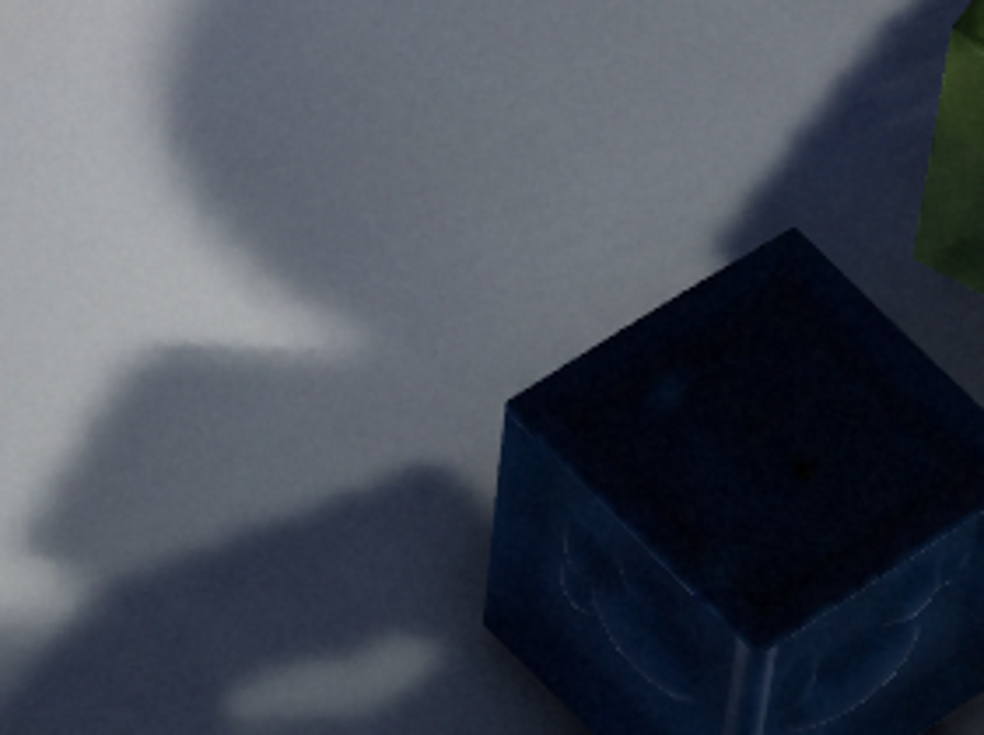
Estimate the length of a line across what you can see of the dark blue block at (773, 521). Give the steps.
Physical span ≈ 7.5 cm
Endpoints: (577, 717), (934, 361)
Span in the image = √((934 − 577)² + (717 − 361)²) = 504 px
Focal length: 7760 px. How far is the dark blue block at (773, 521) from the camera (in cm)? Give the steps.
Distance from the camera = focal length × physical span / span in the image = 7760 × 7.5 / 504 = 115.5 cm
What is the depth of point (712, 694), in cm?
109.3
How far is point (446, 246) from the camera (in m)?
1.17
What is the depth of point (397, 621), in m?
1.13
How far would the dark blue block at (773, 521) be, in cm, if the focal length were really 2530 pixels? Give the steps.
Distance from the camera = focal length × physical span / span in the image = 2530 × 7.5 / 504 = 37.6 cm
